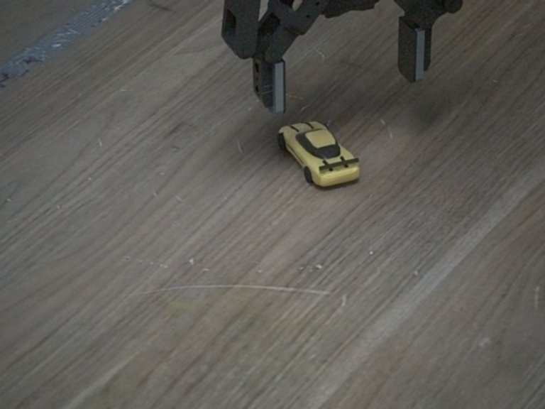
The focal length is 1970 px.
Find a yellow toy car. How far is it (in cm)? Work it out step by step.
Pixel: (310, 138)
Edges: (303, 168), (335, 137)
Apparent size = √((335 - 303)² + (168 - 137)²) = 45 px
Real size ≈ 2.9 cm
Depth = focal length × real size / apparent size = 1970 × 2.9 / 45 = 127.0 cm
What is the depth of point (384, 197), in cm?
120.5
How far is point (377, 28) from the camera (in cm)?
138.4
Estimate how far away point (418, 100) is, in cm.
130.2
